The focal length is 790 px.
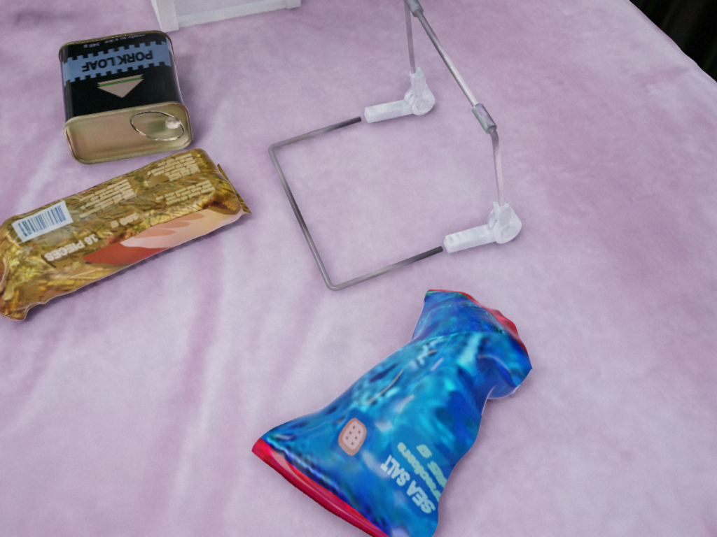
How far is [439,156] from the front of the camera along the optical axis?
2.142 feet

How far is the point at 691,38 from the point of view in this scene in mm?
1126

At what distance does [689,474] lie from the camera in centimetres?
51.1

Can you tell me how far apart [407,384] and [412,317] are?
0.333 ft

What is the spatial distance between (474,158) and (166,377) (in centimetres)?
30.5

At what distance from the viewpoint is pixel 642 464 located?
51.3cm

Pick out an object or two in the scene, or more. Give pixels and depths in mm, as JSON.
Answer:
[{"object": "metal wire stand", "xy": [504, 231], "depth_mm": 592}, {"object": "blue snack bag", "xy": [403, 428], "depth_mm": 464}, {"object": "luncheon meat can", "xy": [118, 118], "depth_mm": 601}, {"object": "gold biscuit packet", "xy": [69, 230], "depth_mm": 531}]

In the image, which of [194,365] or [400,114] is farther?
[400,114]

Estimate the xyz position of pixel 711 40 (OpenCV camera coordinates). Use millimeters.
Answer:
(501, -323, 1118)

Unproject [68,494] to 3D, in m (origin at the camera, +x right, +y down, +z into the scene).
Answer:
(-0.177, 0.139, 0.482)

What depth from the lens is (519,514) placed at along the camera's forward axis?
1.608ft

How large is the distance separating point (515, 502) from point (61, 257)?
0.335m

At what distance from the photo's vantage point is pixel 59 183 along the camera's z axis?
24.26 inches

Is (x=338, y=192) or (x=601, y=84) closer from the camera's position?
(x=338, y=192)

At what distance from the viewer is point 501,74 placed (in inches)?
28.03

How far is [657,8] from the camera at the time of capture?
1.109 metres

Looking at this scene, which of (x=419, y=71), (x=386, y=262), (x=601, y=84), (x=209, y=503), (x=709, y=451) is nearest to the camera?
(x=209, y=503)

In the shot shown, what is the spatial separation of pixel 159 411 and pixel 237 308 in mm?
91
